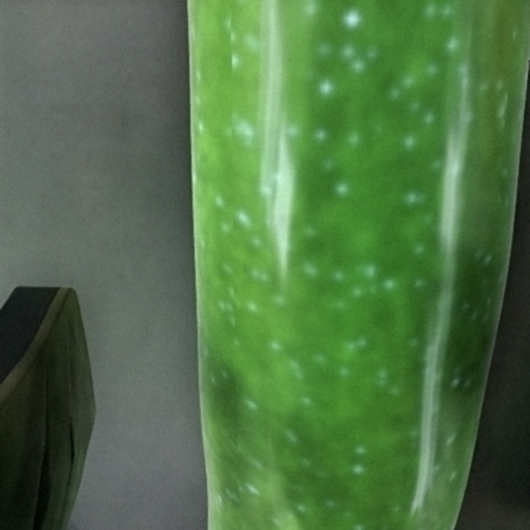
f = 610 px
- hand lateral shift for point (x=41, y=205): 45 mm left.
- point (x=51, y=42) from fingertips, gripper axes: 39 mm left, then 35 mm up, then 24 mm forward.
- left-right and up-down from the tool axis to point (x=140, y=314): 31 mm left, then 11 mm down.
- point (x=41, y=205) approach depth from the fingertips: 24 mm.
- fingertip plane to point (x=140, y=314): 24 mm.
